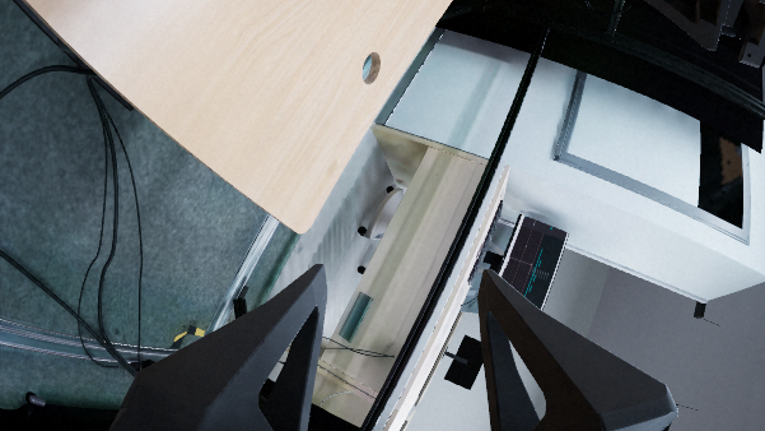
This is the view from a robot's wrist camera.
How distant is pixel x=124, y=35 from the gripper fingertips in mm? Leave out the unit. 244
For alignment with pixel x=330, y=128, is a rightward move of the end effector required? no
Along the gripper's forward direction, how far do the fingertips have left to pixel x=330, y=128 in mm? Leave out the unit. 351
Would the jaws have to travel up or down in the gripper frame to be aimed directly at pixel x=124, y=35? up
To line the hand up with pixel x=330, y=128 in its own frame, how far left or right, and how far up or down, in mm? left by 102, down by 57
